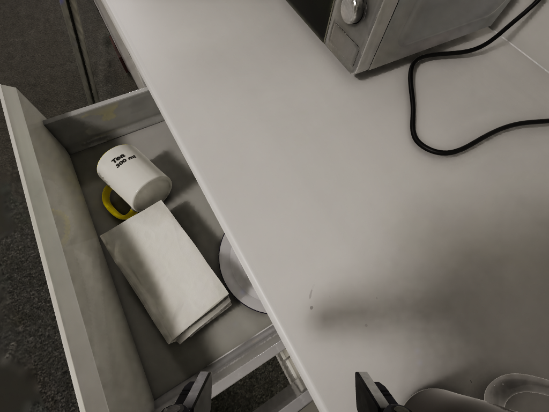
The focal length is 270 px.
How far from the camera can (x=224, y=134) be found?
348 mm

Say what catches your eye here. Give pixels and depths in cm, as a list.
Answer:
- white mug [129, 176]: 44.3 cm

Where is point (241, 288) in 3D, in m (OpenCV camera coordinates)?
(-0.055, 0.137, 0.449)

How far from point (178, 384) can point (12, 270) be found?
1.169m

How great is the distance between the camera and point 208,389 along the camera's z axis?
151 millimetres

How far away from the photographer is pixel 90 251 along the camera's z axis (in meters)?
0.423

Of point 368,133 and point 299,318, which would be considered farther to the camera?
point 368,133

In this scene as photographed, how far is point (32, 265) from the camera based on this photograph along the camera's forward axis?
3.655ft

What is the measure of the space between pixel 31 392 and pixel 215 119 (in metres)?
1.232

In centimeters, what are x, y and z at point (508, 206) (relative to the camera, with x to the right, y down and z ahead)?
(28.7, 0.1, 33.0)

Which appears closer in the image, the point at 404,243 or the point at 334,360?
the point at 334,360

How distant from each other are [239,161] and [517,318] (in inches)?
13.47

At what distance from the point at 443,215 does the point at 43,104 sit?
1.925 metres

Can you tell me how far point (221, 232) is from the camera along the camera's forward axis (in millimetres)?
496

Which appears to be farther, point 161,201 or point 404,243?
point 161,201

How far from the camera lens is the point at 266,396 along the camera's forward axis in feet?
3.212

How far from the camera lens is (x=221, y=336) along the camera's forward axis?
0.425 metres

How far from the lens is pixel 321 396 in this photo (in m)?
0.238
